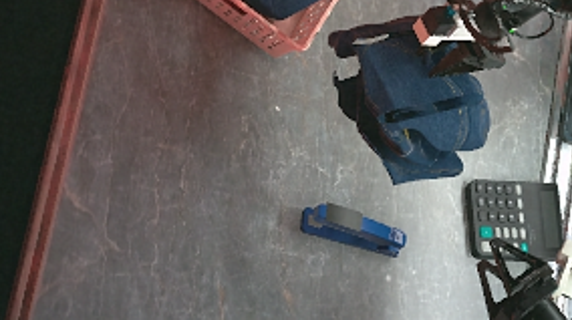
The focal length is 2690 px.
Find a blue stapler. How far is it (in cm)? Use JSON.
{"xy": [381, 234], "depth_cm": 376.9}
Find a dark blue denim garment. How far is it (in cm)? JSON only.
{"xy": [395, 119], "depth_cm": 351.8}
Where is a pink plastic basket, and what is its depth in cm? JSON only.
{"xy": [274, 37], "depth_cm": 379.3}
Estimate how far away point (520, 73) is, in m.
4.022
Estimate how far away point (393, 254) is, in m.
3.801
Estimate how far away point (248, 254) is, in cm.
372.0
